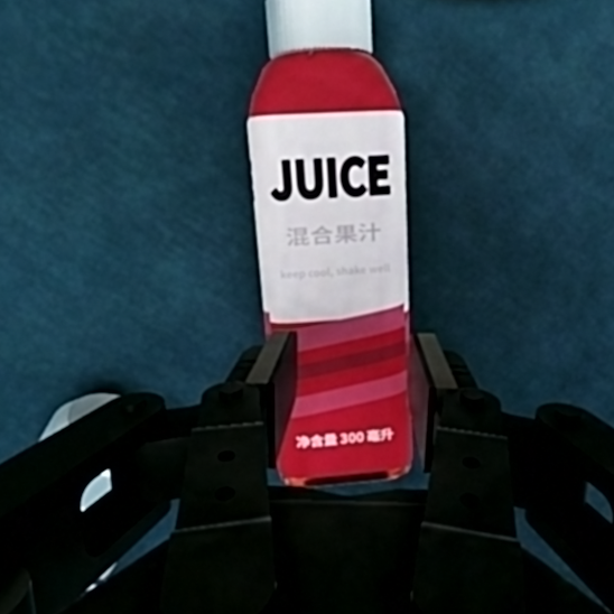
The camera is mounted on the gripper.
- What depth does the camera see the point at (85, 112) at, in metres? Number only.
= 0.23
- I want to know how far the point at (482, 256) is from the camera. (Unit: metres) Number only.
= 0.25
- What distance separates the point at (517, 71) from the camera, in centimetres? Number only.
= 22
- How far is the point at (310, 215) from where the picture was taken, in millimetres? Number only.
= 186
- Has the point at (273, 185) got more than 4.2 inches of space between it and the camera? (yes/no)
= Yes.
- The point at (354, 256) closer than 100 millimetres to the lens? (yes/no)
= No.
